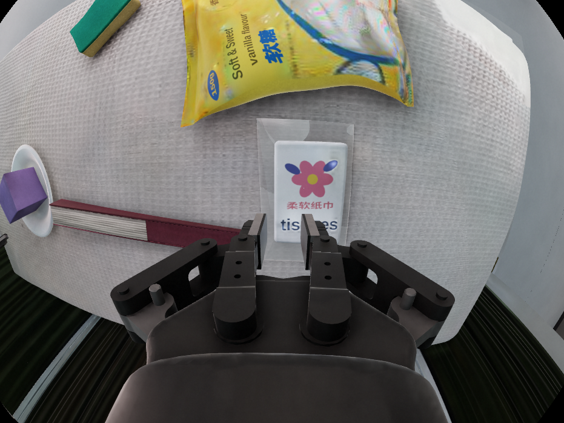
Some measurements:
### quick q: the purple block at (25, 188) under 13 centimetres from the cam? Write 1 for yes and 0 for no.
0

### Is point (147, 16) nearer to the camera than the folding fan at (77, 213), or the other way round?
Point (147, 16).

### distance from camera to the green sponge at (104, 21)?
14.8 centimetres.

